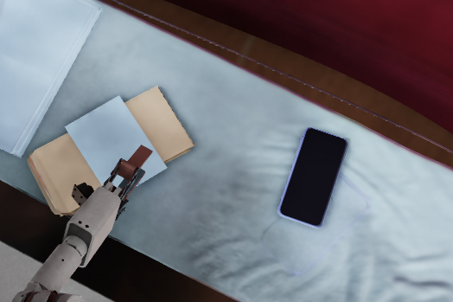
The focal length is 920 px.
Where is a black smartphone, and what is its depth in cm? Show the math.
Position in the image: (315, 144)
Opposite edges: (298, 222), (328, 132)
Size in pixels = sqrt((328 - 298)^2 + (222 - 132)^2) = 95 px
Actual size: about 16.2 cm
Distance = focal length * actual size / size in pixels = 920 * 16.2 / 95 = 156.9 cm
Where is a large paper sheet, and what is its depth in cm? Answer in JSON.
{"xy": [19, 40], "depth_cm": 158.5}
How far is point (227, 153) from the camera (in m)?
1.534
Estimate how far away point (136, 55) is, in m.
1.588
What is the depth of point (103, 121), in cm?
153.0
